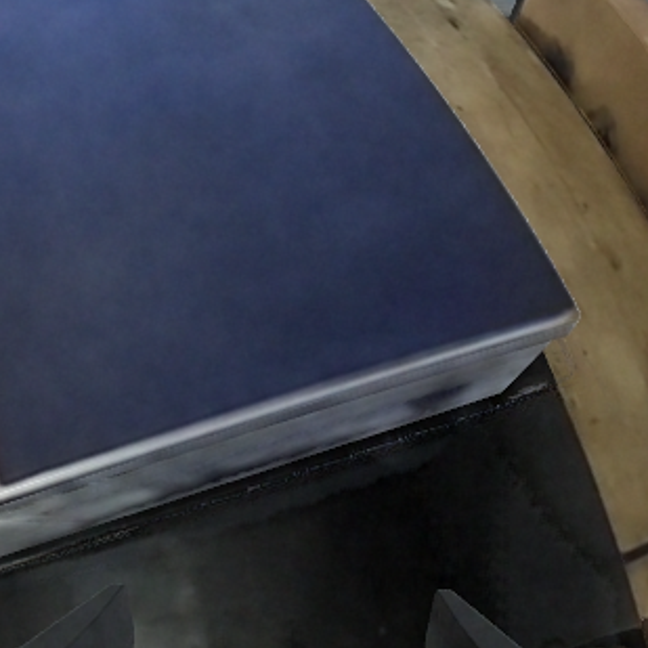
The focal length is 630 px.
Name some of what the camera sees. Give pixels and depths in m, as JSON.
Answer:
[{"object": "weighing scale", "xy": [321, 227], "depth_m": 0.234}]

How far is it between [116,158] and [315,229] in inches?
3.37

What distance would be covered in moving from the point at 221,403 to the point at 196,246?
61 millimetres

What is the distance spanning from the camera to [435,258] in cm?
23.3

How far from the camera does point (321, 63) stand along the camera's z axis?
0.915 ft

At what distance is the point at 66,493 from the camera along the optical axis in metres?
0.203

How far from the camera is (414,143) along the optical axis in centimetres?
26.0

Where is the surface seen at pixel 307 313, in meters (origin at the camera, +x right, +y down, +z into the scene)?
(-0.006, -0.004, 0.216)

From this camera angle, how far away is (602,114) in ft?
1.531

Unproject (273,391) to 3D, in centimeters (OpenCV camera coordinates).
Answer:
(-1.6, 2.1, 20.2)

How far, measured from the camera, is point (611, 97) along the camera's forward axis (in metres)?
0.451

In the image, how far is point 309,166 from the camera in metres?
0.247

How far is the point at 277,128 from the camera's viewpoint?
25.6 centimetres
